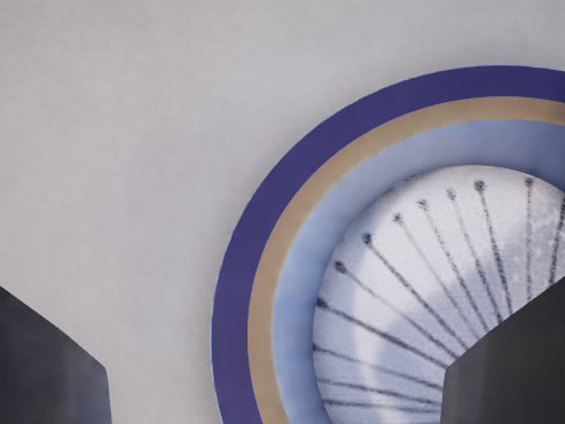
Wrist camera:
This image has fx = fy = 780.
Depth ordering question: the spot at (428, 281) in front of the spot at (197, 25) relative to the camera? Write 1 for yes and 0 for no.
1
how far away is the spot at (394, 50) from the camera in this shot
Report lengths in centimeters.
17.5
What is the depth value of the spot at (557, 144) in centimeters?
14.3
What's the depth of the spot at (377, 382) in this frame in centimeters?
14.7
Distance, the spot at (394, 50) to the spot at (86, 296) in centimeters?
8.6
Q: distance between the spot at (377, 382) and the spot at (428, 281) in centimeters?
2.2
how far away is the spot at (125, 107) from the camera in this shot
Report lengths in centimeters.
17.1
